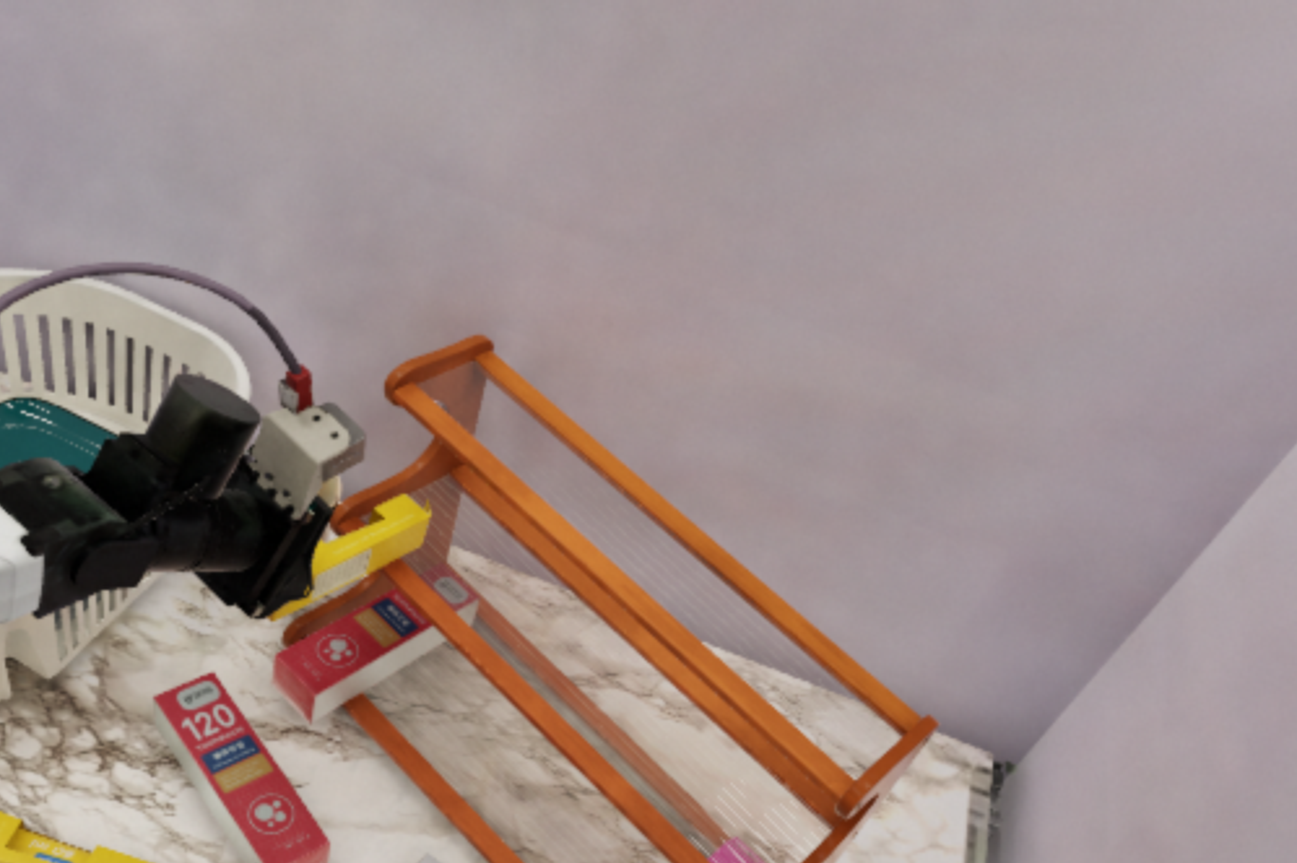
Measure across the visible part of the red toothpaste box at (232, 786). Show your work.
Physical size: about 6.7 cm
Endpoints: (205, 805), (275, 759)
Size in pixels = sqrt((275 - 205)^2 + (805 - 759)^2) = 84 px
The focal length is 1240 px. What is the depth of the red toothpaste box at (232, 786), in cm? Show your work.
Distance from the camera = focal length * physical size / size in pixels = 1240 * 6.7 / 84 = 98.9 cm
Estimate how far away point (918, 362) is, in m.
1.008
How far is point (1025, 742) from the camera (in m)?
1.274
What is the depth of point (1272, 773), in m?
0.838
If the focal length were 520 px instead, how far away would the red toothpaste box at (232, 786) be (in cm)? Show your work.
Distance from the camera = focal length * physical size / size in pixels = 520 * 6.7 / 84 = 41.5 cm
